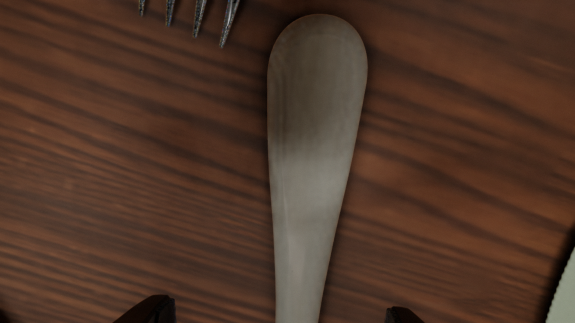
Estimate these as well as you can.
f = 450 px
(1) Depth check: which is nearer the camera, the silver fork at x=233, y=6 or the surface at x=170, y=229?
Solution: The silver fork at x=233, y=6.
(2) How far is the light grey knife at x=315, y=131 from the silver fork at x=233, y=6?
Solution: 3.2 centimeters.
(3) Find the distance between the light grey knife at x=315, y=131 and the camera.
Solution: 10.1 centimeters.
